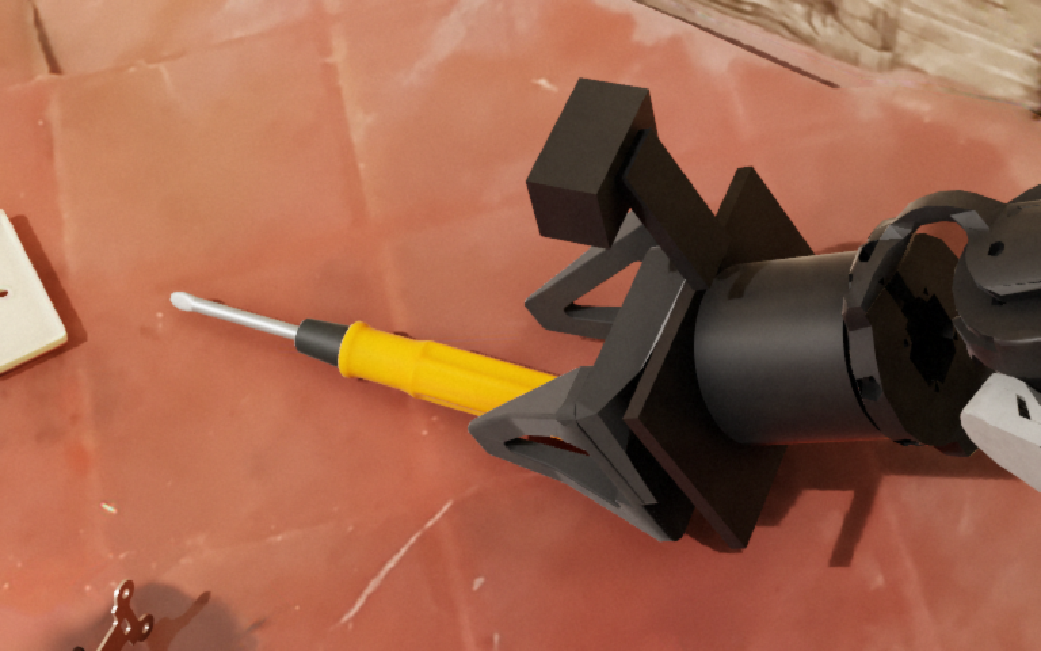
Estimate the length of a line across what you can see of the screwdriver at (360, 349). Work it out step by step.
Actual span ≈ 2.0 cm
Edges: (352, 378), (367, 324)
Span in the image = √((367 − 352)² + (378 − 324)²) = 56 px
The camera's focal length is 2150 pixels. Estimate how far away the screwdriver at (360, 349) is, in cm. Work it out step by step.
Depth = focal length × actual span ÷ span in the image = 2150 × 2.0 ÷ 56 = 76.8 cm
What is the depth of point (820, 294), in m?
0.63
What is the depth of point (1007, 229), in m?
0.58
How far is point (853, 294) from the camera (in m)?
0.61
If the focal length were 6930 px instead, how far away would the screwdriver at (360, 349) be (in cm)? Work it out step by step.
Depth = focal length × actual span ÷ span in the image = 6930 × 2.0 ÷ 56 = 247.5 cm
